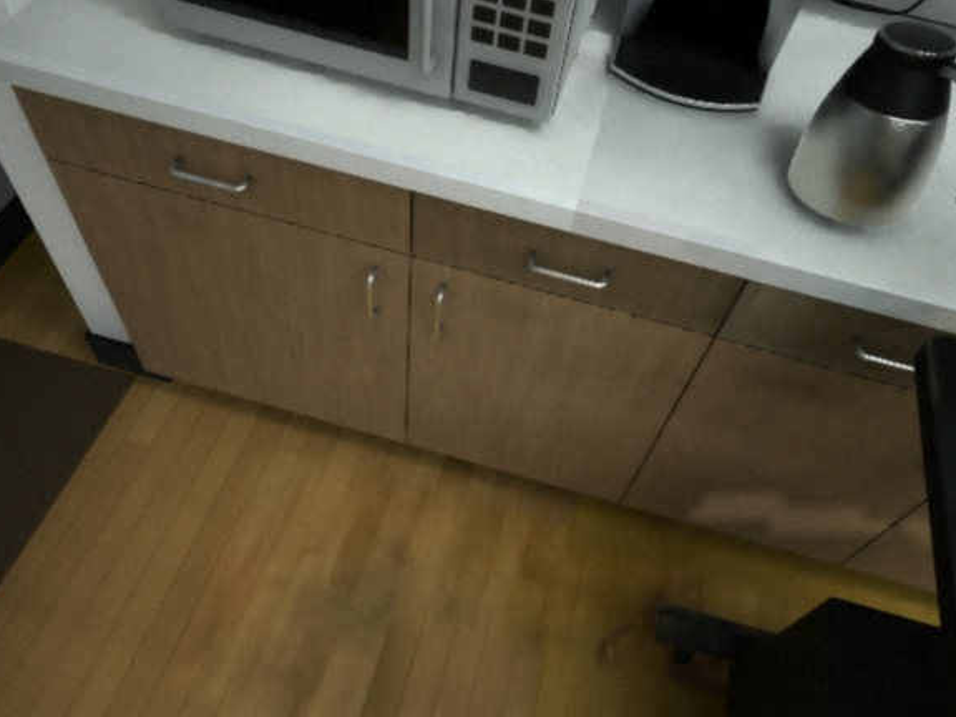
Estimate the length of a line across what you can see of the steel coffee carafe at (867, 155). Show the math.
Physical span: about 18.9 cm
Endpoints: (832, 218), (922, 58)
Apparent span = sqrt((922 - 832)^2 + (218 - 58)^2) = 184 px
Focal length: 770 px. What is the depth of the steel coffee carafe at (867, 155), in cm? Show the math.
Distance from the camera = focal length * physical span / apparent span = 770 * 18.9 / 184 = 79.1 cm
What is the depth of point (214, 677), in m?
1.311
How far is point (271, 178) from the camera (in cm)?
101.4
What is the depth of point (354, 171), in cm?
92.5
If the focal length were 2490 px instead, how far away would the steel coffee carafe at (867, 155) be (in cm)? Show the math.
Distance from the camera = focal length * physical span / apparent span = 2490 * 18.9 / 184 = 255.8 cm
